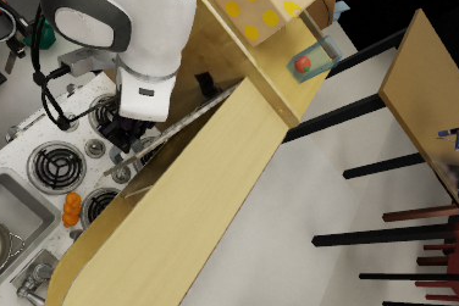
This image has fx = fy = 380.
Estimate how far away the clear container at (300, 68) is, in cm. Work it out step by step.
Real size ≈ 12.1 cm
Opposite edges: (291, 75), (338, 46)
Size in the image = sqrt((338 - 291)^2 + (75 - 46)^2) = 55 px
Distance from the camera = focal length * real size / size in the image = 380 * 12.1 / 55 = 83.6 cm
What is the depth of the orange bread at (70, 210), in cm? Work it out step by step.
Real size ≈ 8.2 cm
Opposite edges: (69, 227), (73, 192)
Size in the image = sqrt((73 - 69)^2 + (227 - 192)^2) = 35 px
Distance from the camera = focal length * real size / size in the image = 380 * 8.2 / 35 = 89.0 cm
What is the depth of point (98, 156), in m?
1.005
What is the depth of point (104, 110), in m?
1.047
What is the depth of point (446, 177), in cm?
143.7
